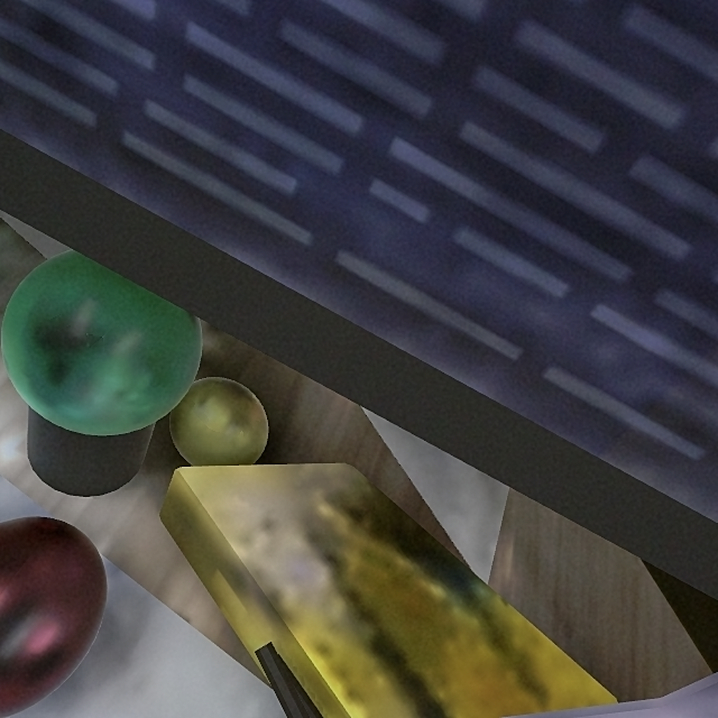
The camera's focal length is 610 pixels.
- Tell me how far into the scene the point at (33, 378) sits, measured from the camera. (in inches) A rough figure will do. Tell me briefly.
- Approximately 7 in.
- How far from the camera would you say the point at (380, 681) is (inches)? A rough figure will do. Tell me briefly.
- Somewhere near 7 in.
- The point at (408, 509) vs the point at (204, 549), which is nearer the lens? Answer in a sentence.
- That's the point at (204, 549).
